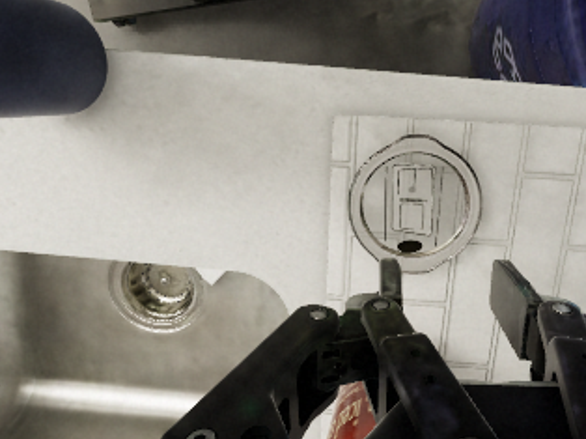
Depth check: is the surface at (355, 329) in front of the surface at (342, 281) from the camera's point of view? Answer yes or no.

yes

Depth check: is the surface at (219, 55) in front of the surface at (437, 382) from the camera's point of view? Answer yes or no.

no

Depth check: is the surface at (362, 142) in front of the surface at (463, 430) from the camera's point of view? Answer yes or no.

no

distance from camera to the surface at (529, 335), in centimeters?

11.9 centimetres

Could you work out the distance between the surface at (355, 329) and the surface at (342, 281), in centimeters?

17.3 centimetres

